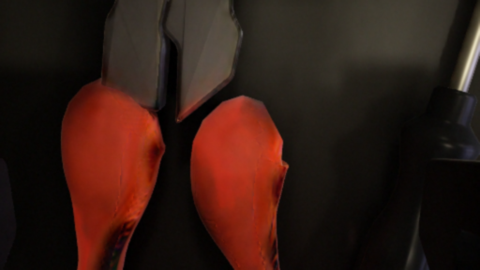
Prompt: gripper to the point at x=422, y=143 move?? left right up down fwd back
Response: 4.2 cm right; 0.1 cm up; 2.3 cm forward

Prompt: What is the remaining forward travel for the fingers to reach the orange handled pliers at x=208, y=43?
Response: 2.8 cm

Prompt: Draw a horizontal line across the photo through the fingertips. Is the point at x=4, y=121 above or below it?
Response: above

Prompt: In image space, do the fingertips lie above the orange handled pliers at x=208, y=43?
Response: no

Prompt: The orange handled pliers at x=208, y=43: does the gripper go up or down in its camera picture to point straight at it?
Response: up

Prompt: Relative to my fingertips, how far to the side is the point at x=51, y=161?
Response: 4.1 cm left

